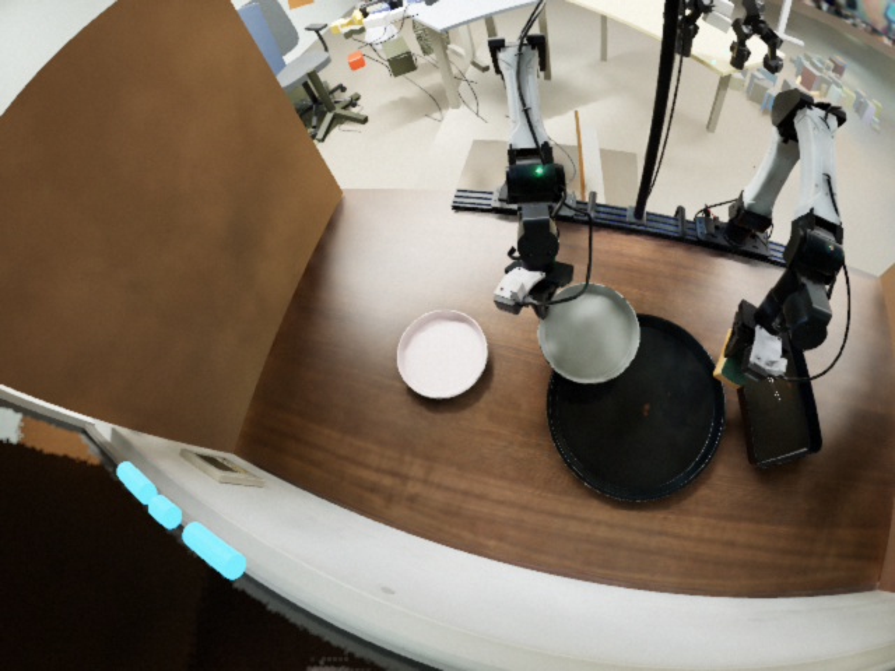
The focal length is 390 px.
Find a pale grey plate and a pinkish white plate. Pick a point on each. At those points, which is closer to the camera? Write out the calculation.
Pale grey plate: at (603, 334), depth ≈ 65.0 cm
Pinkish white plate: at (427, 365), depth ≈ 78.0 cm
Compare the depths: 65.0 < 78.0
Closer to the camera: pale grey plate
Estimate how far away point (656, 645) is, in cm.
27.8
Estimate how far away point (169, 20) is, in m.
0.381
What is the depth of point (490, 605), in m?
0.368
